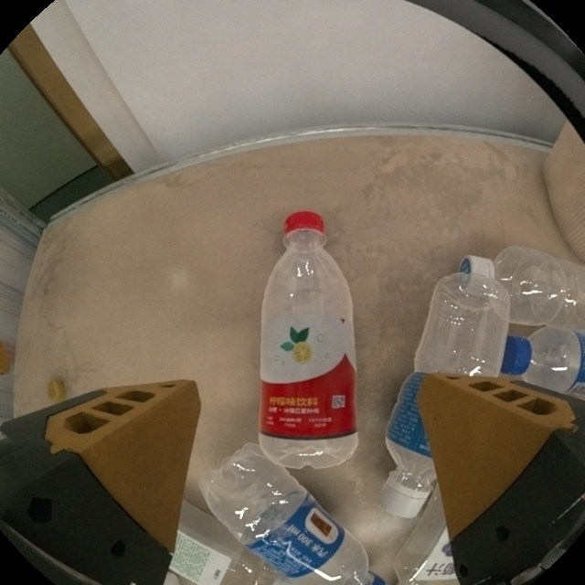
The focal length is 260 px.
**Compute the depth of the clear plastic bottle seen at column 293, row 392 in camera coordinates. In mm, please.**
128 millimeters or so.

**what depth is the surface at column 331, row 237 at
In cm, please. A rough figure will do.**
The depth is 23 centimeters.

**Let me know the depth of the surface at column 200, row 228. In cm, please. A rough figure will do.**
Approximately 25 centimeters.

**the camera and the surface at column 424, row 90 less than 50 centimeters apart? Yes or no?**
yes

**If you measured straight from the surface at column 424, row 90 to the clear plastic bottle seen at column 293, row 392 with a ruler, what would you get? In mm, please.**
It comes to 432 millimeters.

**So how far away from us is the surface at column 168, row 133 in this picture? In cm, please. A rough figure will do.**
It's roughly 33 centimeters from the lens.

